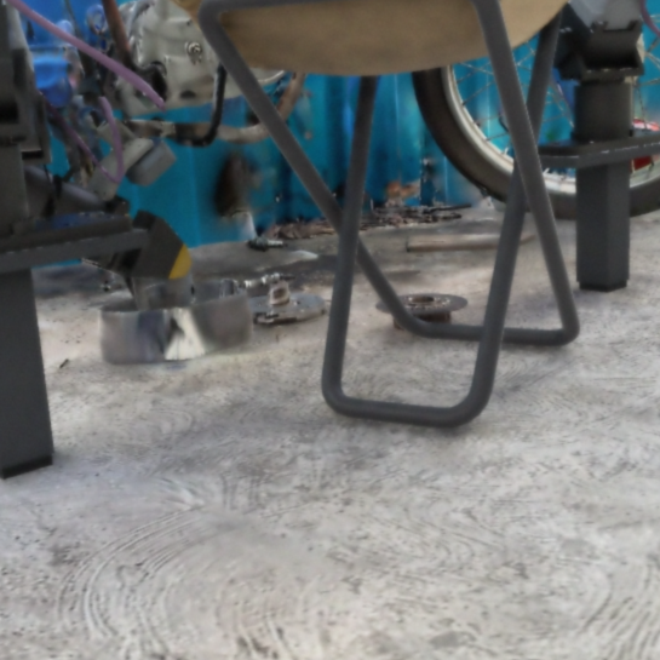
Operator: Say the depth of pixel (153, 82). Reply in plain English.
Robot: The estimated depth of pixel (153, 82) from the camera is 118.6 cm.
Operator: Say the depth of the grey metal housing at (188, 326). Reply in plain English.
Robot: The estimated depth of the grey metal housing at (188, 326) from the camera is 101.9 cm.
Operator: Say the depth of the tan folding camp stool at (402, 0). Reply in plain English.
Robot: The estimated depth of the tan folding camp stool at (402, 0) from the camera is 72.9 cm.
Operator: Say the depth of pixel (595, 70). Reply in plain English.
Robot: The estimated depth of pixel (595, 70) from the camera is 118.5 cm.
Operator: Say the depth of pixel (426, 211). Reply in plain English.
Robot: The estimated depth of pixel (426, 211) from the camera is 180.3 cm.
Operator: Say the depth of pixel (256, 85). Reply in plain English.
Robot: The estimated depth of pixel (256, 85) from the camera is 82.7 cm.
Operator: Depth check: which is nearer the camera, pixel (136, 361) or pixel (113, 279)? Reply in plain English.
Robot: Of pixel (136, 361) and pixel (113, 279), nearest the camera position is pixel (136, 361).
